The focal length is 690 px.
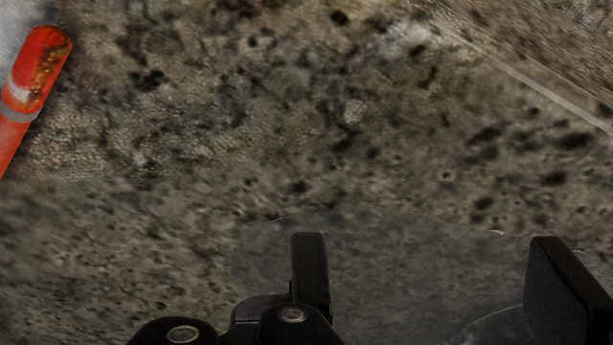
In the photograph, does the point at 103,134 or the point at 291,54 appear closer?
the point at 291,54

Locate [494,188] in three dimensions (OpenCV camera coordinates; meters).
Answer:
(0.091, 0.008, 0.333)

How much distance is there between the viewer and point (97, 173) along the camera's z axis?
1.162 feet

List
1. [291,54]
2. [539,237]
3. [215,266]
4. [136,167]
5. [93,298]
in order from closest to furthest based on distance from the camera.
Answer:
[539,237] → [291,54] → [136,167] → [215,266] → [93,298]

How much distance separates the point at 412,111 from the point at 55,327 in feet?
1.00

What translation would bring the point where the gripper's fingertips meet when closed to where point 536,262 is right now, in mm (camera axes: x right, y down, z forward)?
(26, -3, -10)

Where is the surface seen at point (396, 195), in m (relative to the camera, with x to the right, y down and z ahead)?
(0.045, 0.011, 0.343)

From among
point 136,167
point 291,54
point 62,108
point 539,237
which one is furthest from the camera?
point 136,167

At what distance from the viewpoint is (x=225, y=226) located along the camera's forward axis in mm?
374

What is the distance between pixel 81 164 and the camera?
350 mm

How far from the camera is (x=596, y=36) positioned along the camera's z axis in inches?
15.45

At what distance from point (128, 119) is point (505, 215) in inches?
7.51

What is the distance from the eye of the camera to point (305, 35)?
0.924 ft

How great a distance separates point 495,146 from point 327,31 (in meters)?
0.10

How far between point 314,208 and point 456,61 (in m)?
0.11

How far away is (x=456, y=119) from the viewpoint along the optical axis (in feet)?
1.00

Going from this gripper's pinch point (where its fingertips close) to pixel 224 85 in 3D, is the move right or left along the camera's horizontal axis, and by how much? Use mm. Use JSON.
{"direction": "left", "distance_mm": 64}

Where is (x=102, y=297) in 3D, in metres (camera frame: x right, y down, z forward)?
(-0.130, 0.079, 0.437)

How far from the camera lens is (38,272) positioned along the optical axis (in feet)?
1.39

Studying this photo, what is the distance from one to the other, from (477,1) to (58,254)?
27.5 cm

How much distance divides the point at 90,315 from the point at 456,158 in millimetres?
270

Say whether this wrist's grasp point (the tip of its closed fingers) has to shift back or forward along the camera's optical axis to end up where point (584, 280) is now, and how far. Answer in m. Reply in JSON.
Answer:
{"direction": "back", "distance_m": 0.029}

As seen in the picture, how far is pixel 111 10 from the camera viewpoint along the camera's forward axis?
28.2 centimetres

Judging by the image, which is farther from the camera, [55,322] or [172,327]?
[55,322]

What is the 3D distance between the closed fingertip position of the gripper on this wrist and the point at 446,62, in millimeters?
136

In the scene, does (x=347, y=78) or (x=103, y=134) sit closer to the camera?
(x=347, y=78)

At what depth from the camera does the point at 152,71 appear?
0.993 ft
